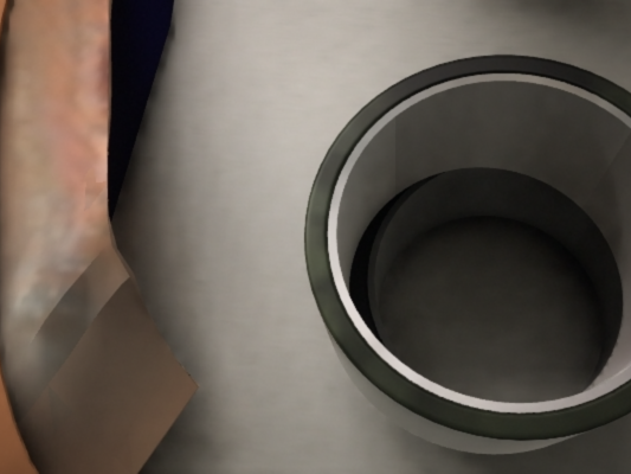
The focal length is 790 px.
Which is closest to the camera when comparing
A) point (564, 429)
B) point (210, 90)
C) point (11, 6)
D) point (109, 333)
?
point (564, 429)

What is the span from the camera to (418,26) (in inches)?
12.24

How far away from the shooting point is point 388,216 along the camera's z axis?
23.5 centimetres

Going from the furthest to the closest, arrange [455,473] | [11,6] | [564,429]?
[11,6]
[455,473]
[564,429]

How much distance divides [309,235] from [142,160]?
143mm

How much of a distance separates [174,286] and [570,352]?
0.458ft

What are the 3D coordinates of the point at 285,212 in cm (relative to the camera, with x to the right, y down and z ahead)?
(-1.1, -0.9, 29.1)

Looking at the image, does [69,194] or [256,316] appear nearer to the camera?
[69,194]

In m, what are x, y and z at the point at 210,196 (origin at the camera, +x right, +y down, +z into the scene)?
(-0.040, -0.015, 0.297)

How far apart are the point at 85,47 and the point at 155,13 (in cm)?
5.6

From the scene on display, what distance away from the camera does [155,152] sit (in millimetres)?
305

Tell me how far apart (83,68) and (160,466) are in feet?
0.445

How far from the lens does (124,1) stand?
0.303 m

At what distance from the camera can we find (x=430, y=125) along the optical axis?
204mm

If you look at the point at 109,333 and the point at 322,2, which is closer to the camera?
the point at 109,333

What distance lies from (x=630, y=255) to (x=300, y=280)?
0.115 metres

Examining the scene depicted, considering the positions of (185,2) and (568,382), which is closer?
(568,382)

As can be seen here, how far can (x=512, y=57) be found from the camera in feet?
0.622

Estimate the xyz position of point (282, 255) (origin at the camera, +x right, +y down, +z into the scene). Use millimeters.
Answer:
(-12, 7, 286)

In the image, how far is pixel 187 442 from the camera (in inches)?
10.56

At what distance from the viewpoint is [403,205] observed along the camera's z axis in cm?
23.7

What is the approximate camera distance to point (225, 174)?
0.299 meters

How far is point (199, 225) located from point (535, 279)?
0.401 feet
